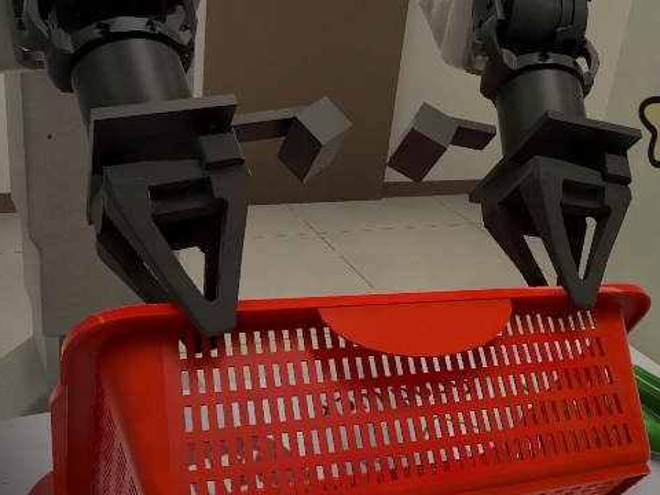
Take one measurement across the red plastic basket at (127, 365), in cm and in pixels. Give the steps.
Actual size ≈ 31.9 cm
Edge pixels: (55, 389), (637, 389)
Apparent size = 637 − 55 = 582 px
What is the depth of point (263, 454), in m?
0.346
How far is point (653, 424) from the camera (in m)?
0.735
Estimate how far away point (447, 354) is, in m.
0.377
